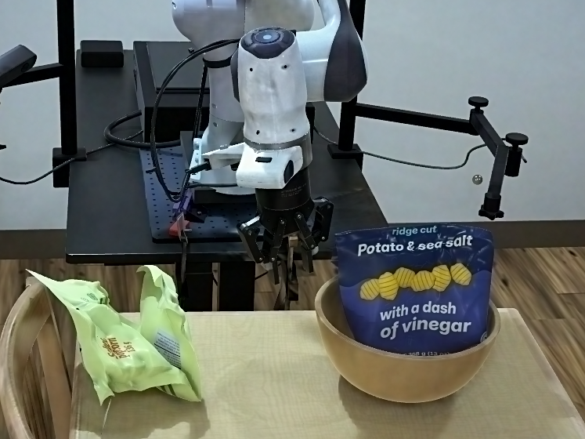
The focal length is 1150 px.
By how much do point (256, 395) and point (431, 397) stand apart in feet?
0.849

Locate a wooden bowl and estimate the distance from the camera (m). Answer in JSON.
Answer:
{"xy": [376, 368], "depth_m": 1.621}

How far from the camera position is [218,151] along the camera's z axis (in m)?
1.581

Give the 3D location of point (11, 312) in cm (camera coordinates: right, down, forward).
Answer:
(-40.9, 13.5, 167.9)

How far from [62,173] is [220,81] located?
49.3cm

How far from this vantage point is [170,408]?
167.2 centimetres

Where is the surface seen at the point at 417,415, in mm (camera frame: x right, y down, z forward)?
(183, 287, 1696)

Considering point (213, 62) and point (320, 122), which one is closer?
point (213, 62)

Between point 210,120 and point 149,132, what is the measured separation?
37.1 cm

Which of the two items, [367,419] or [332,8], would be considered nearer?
[332,8]

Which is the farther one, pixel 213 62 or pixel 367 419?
pixel 213 62

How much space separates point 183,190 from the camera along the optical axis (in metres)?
1.552

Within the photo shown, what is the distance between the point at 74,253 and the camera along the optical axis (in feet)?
6.665

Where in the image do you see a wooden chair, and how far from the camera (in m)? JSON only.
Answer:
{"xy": [16, 366], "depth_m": 1.589}

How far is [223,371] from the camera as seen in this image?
1.768 m

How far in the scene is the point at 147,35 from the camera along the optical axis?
135.48 inches

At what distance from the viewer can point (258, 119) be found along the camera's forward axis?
1.483m

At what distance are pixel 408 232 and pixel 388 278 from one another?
0.263 ft

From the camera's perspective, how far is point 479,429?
167.1cm
